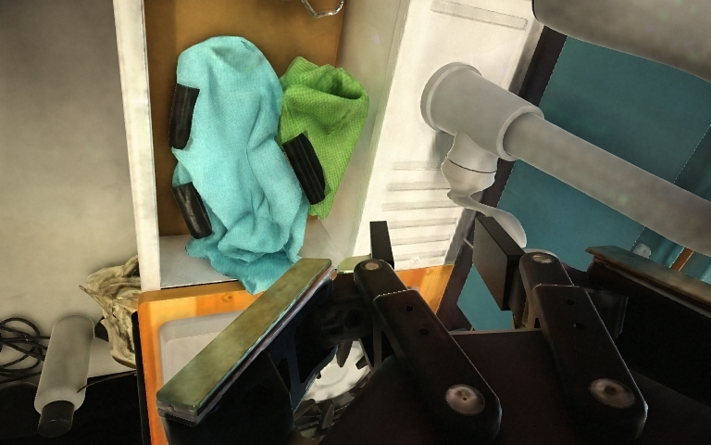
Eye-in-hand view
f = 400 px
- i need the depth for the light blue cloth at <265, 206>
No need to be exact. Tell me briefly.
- The camera sees the light blue cloth at <265, 206> at a depth of 31 centimetres.
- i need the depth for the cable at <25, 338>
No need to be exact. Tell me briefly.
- The camera sees the cable at <25, 338> at a depth of 86 centimetres.
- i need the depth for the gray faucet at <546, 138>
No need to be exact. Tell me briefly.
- The camera sees the gray faucet at <546, 138> at a depth of 21 centimetres.
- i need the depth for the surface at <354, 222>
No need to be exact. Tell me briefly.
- The camera sees the surface at <354, 222> at a depth of 34 centimetres.
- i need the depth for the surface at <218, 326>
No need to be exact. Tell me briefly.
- The camera sees the surface at <218, 326> at a depth of 31 centimetres.
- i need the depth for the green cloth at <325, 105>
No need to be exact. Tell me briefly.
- The camera sees the green cloth at <325, 105> at a depth of 26 centimetres.
